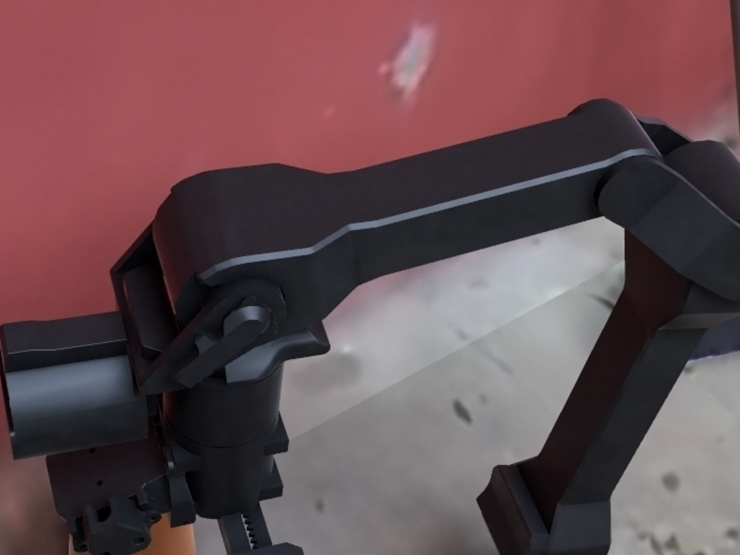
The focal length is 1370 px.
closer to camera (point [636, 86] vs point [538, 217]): point [538, 217]
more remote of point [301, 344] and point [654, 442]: point [654, 442]
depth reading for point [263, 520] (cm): 71.4
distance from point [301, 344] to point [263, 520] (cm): 12.6
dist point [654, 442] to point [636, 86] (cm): 35.2
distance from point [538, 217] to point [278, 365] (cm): 13.8
